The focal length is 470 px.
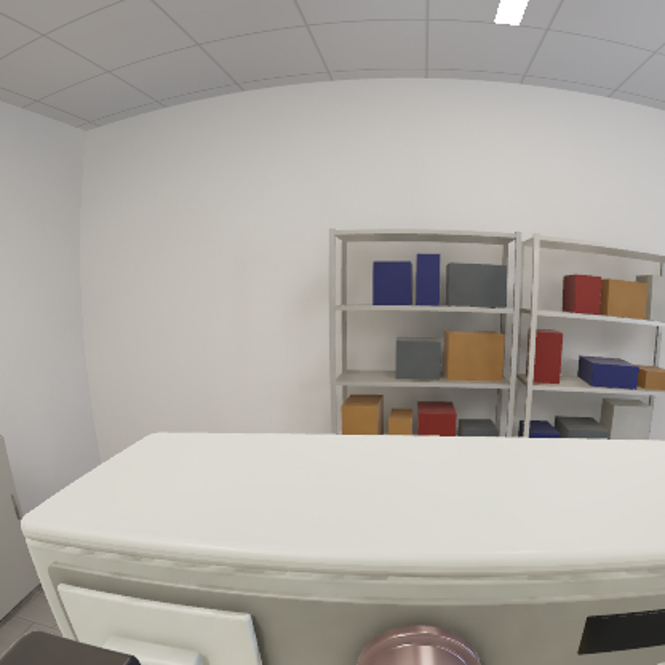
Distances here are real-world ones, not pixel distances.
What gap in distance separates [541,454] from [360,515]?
12.1cm

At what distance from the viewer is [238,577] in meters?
0.16

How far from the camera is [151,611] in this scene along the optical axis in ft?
0.52

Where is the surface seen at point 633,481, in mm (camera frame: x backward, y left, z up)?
(-188, -148, -68)

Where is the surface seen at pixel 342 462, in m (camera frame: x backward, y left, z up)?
(-0.238, -0.005, -0.067)

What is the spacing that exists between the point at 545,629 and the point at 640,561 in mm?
44

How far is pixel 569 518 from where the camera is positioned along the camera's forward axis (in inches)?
6.24

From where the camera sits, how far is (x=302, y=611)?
152 mm

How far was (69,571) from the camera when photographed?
0.564ft

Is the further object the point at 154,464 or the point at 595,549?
the point at 154,464

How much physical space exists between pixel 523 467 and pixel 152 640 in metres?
0.20

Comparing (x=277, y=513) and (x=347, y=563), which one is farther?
(x=277, y=513)

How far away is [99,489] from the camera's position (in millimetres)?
212

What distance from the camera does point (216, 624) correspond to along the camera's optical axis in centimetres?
15.4

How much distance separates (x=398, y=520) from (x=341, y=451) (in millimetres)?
88

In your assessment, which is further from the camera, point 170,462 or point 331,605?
point 170,462

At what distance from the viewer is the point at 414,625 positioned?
0.468 feet
